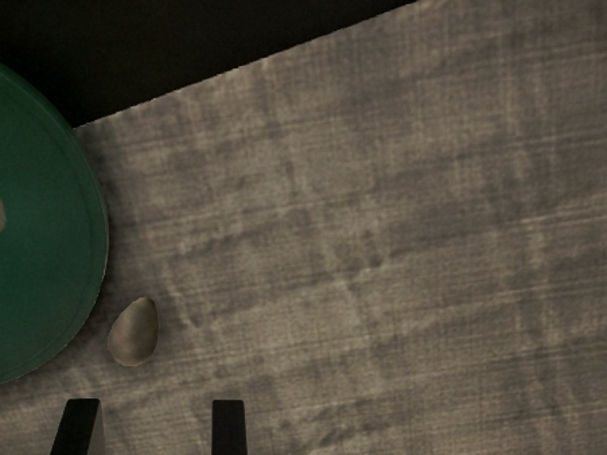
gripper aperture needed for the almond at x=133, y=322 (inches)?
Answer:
It measures about 0.5 in.
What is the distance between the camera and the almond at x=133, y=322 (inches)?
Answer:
Estimated at 7.5 in.
